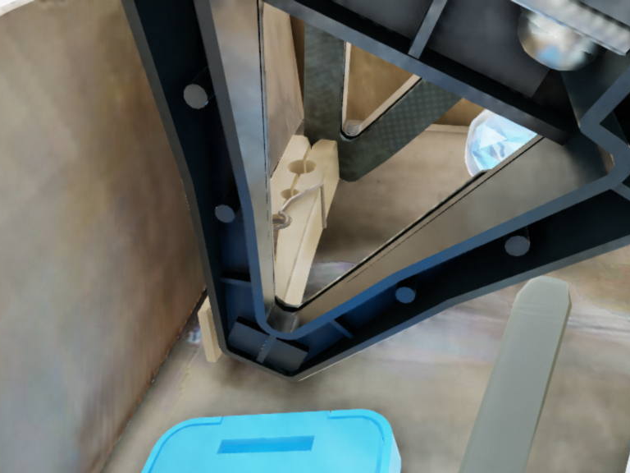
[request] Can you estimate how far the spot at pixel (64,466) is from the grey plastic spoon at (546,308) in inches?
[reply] Approx. 3.4 inches.
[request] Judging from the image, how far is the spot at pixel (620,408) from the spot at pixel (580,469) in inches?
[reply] Approx. 0.6 inches.
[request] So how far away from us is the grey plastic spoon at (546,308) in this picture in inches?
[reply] Approx. 4.8 inches.
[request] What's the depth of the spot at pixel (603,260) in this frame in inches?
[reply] Approx. 5.5 inches.
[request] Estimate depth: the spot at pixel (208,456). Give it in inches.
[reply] Approx. 3.6 inches.
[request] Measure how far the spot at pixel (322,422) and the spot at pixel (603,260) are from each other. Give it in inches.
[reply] Approx. 3.2 inches.
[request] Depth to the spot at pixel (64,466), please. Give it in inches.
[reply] Approx. 3.5 inches.
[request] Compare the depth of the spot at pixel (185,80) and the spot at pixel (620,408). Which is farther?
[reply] The spot at pixel (620,408).
